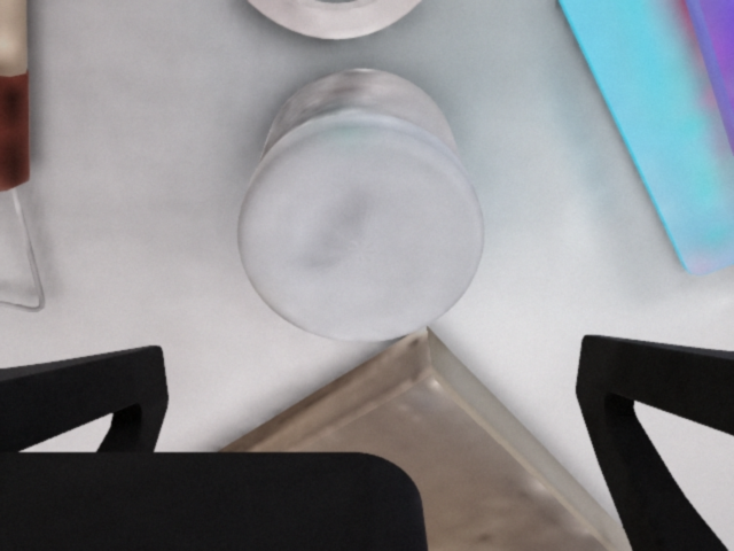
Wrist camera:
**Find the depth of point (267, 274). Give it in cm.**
14.9 centimeters

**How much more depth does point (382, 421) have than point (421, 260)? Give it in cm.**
7.2 centimeters

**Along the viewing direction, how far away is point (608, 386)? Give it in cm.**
11.2 centimeters

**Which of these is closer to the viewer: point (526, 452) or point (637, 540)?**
Point (637, 540)

